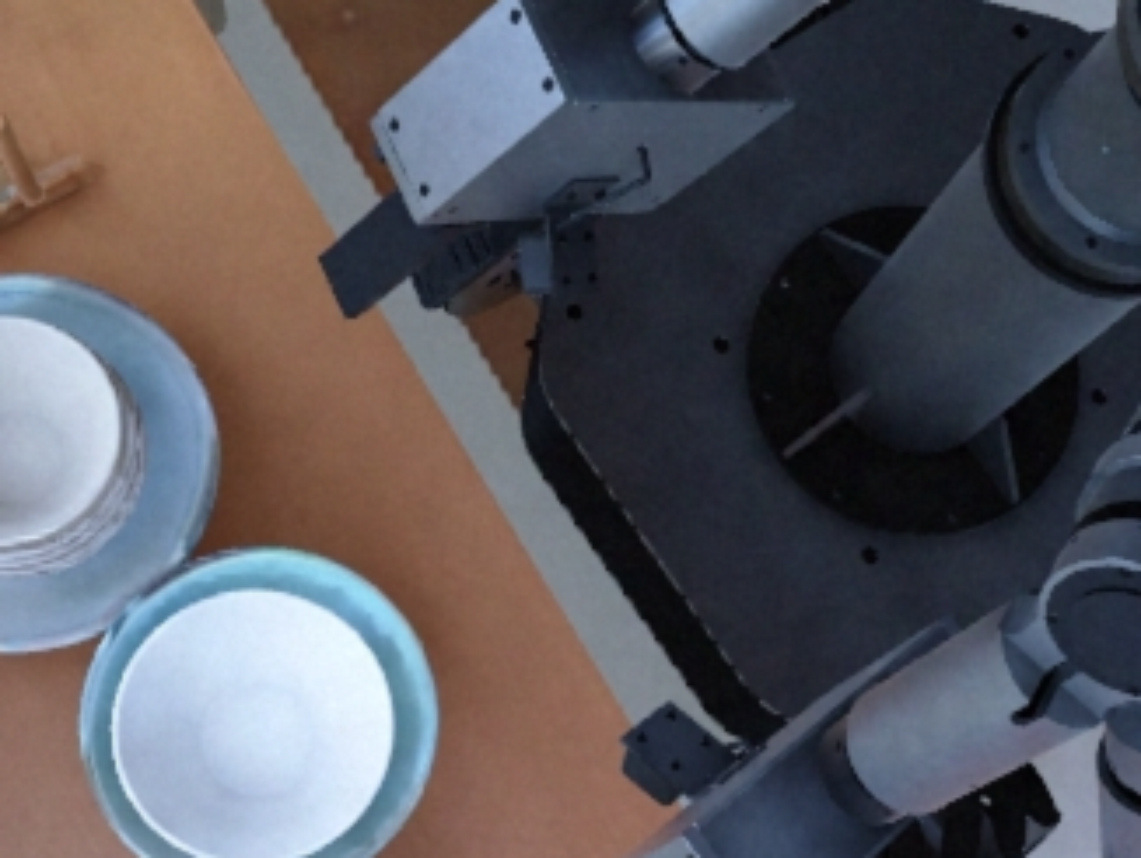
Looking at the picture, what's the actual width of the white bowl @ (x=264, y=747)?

117 millimeters

